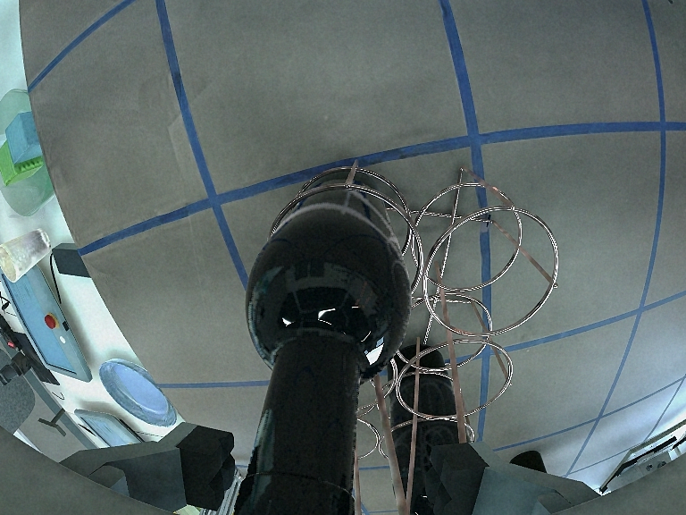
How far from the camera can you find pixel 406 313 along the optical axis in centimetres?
12.0

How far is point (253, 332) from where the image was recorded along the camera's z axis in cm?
11.3

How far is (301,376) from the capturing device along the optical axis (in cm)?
8.2

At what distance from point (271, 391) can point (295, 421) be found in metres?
0.016

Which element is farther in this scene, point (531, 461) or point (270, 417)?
point (531, 461)

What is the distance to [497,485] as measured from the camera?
55 millimetres

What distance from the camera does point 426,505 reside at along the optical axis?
0.177 metres

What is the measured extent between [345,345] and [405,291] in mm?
36

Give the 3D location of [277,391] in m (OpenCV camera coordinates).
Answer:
(-0.018, 0.036, 0.081)

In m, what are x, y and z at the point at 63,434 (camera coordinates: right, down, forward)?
(-1.432, 0.910, 1.030)

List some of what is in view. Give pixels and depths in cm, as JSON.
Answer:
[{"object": "copper wire rack", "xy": [398, 486], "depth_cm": 9.8}, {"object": "green block", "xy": [23, 173], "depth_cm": 32.0}, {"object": "cup", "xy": [38, 246], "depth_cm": 39.7}]

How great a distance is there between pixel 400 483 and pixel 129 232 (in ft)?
1.164

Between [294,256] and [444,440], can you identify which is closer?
[294,256]

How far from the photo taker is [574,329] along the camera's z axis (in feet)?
1.040

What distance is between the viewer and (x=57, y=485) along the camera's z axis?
0.076 ft

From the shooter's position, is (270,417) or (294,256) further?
(294,256)

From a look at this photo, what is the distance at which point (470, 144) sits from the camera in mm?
244

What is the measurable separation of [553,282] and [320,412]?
0.167m
